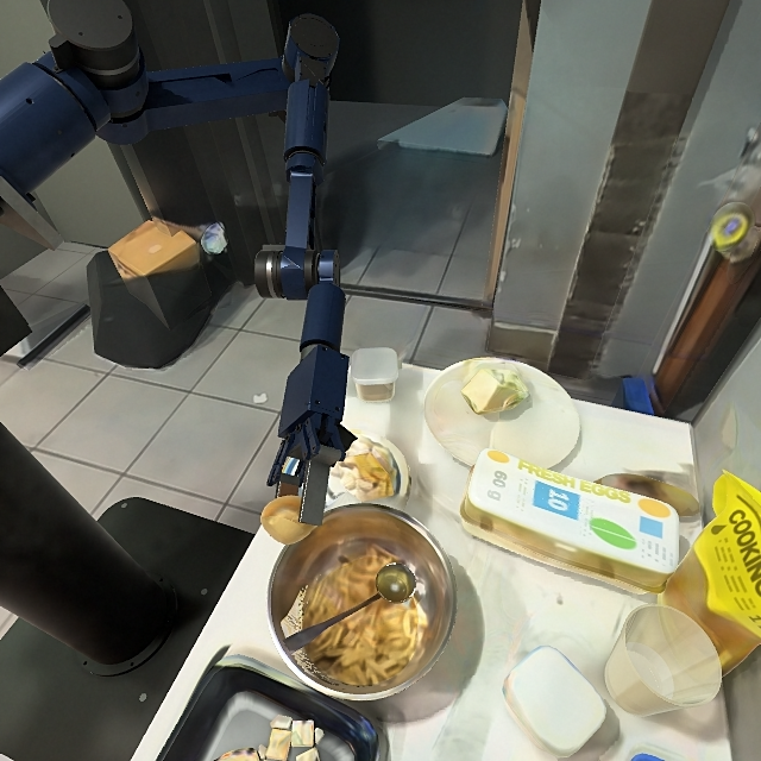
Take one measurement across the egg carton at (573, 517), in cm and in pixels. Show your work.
Real size ≈ 11.5 cm
Edges: (557, 566), (586, 481)
Size in the image = √((586 − 557)² + (566 − 481)²) = 90 px
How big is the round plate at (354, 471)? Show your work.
Real size ≈ 7.6 cm
Edges: (340, 484), (387, 472)
Size in the image = √((387 − 340)² + (484 − 472)²) = 49 px
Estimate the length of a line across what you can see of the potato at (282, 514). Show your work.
Real size ≈ 4.3 cm
Edges: (275, 499), (296, 541)
Size in the image = √((296 − 275)² + (541 − 499)²) = 47 px
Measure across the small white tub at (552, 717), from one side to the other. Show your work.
Real size ≈ 8.9 cm
Edges: (523, 731), (581, 673)
Size in the image = √((581 − 523)² + (731 − 673)²) = 82 px
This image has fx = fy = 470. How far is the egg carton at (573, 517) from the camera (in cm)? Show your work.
Depth = focal length × real size / size in the image = 470 × 11.5 / 90 = 60.1 cm
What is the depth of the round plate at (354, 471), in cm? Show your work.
Depth = focal length × real size / size in the image = 470 × 7.6 / 49 = 72.9 cm
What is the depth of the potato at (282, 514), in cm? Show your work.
Depth = focal length × real size / size in the image = 470 × 4.3 / 47 = 43.0 cm
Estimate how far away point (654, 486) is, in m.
0.67
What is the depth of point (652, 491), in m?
0.66
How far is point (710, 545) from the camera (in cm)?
46.5
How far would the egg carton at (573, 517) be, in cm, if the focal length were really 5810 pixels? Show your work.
Depth = focal length × real size / size in the image = 5810 × 11.5 / 90 = 742.4 cm
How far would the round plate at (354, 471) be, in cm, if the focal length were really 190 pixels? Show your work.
Depth = focal length × real size / size in the image = 190 × 7.6 / 49 = 29.5 cm
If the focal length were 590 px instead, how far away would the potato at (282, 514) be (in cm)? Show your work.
Depth = focal length × real size / size in the image = 590 × 4.3 / 47 = 54.0 cm
